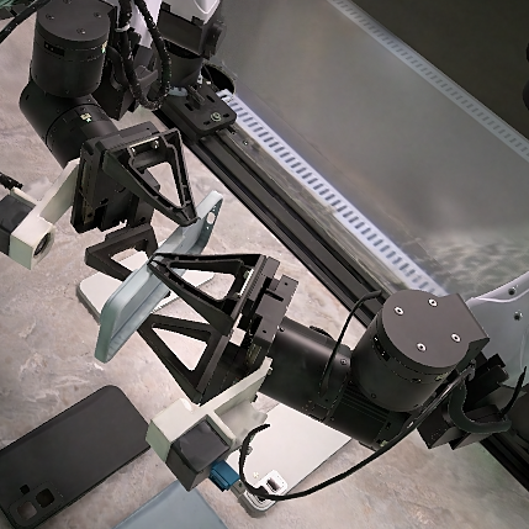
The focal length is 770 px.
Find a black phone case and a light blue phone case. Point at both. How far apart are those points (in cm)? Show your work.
Black phone case: pixel (69, 444), depth ≈ 68.9 cm
Light blue phone case: pixel (120, 303), depth ≈ 50.9 cm
Gap in the image plane ≈ 16.4 cm
Depth gap = 68.9 − 50.9 = 18.0 cm
Straight-line distance = √(gap in the image plane² + depth gap²) = √(16.4² + 18.0²) = 24.4 cm
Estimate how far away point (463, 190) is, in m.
1.08
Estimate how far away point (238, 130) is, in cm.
104.5
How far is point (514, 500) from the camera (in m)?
0.78
